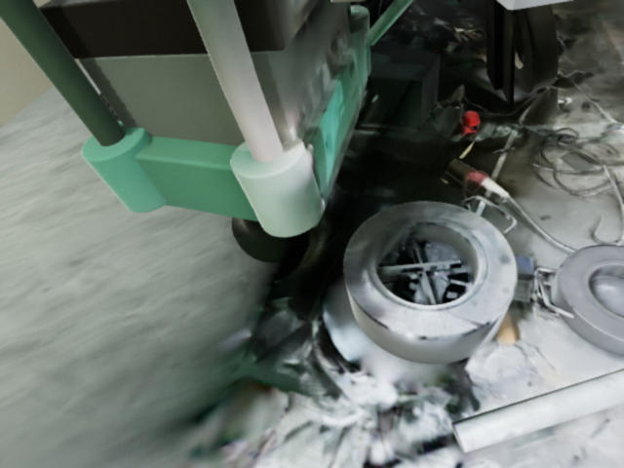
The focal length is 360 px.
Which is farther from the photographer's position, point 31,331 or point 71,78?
point 31,331

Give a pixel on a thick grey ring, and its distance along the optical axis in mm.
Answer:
[437,291], 903 mm

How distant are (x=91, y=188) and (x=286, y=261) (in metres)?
1.062

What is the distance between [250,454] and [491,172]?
1.110m

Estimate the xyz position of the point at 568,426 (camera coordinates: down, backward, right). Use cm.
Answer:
(39.6, -73.8, 52.8)

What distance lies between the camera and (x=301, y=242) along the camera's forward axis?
44.55 inches

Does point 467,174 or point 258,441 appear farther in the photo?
point 467,174

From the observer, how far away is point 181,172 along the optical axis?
75.3 centimetres

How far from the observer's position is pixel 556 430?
0.738 meters

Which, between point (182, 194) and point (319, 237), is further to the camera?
point (319, 237)

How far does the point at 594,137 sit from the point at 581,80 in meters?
0.355

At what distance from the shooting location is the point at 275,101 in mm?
623

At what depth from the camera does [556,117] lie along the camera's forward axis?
132.7 centimetres

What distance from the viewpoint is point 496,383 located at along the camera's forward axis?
813 mm

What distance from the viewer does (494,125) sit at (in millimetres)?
1352

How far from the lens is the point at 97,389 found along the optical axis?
0.992 meters

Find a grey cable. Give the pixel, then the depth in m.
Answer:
[543, 234], 1.015 m

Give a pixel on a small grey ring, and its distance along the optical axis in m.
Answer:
(579, 281), 0.864 m

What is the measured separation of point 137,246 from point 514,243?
1252 millimetres

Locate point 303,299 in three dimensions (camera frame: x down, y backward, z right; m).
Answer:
(0.192, -1.047, -0.024)
